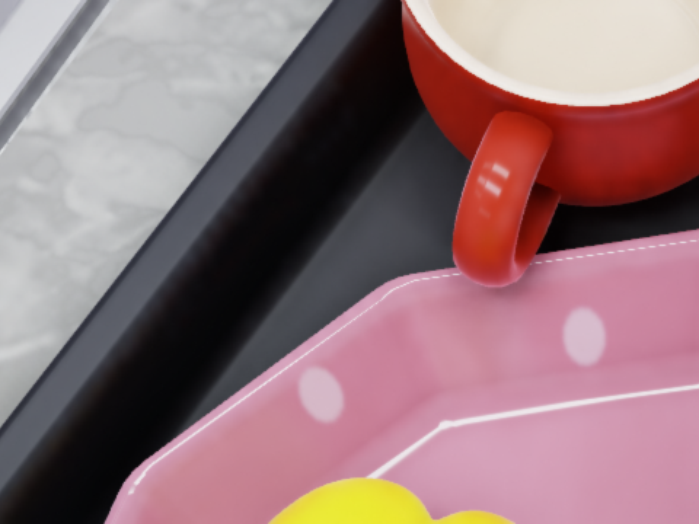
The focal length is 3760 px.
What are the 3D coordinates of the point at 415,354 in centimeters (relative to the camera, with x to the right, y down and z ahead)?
(1.1, 1.5, 59.9)

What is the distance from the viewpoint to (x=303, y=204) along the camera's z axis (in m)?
0.619

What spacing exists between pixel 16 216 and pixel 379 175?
6.2cm

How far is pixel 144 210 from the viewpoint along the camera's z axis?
2.078 feet

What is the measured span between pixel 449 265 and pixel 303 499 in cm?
8.2

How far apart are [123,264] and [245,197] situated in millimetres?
34

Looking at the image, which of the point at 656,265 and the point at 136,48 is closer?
the point at 656,265

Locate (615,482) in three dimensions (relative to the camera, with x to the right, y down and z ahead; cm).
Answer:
(4.2, 3.5, 59.6)

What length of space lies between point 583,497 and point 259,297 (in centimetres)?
6.5

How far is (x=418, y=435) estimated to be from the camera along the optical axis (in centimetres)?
60.1

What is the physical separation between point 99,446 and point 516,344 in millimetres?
68

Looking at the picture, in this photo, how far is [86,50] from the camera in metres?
0.647

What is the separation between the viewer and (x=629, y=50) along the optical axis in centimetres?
62.7

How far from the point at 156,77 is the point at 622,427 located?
105mm

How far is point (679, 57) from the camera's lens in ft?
2.054

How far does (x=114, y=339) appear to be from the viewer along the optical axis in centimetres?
59.5

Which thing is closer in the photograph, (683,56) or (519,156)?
(519,156)

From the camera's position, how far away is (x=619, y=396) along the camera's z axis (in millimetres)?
602

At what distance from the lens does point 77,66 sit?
25.42 inches

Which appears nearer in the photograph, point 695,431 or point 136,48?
point 695,431

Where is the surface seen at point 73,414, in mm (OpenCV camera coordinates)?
(-43, 24, 591)
